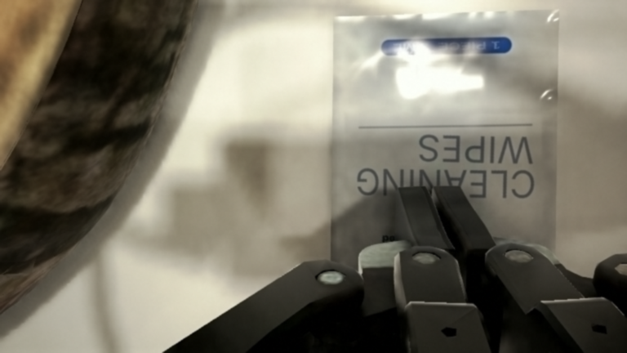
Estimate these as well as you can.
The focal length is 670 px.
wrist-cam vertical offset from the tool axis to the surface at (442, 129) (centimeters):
up by 2.2
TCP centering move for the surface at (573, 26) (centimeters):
right by 3.5 / up by 4.7
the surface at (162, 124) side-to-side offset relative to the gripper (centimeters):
left by 7.0
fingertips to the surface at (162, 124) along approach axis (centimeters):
2.3
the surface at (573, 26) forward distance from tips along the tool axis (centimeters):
1.1
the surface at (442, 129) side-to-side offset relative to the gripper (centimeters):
right by 0.4
